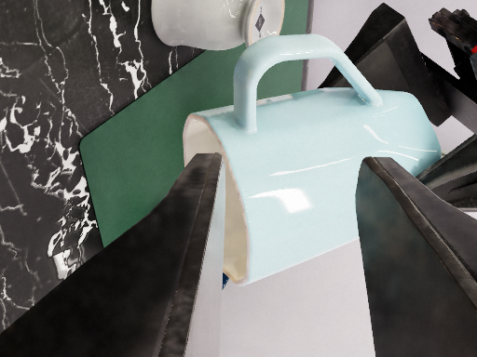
how much left or right till im lined up with pixel (151, 19)
=> Left by 9.1 centimetres.
How far forward must the end effector still travel before its fingertips draw even with pixel (259, 233)?
=> 9.2 centimetres.
Is pixel (146, 64) leftward or rightward of the gripper?
=> Left.
How far do the fingertips need to slide left or right to match up with pixel (259, 233)?
=> Left by 0.3 centimetres.
how far do I still have to push forward to be even with pixel (151, 19)
=> 41.1 centimetres.
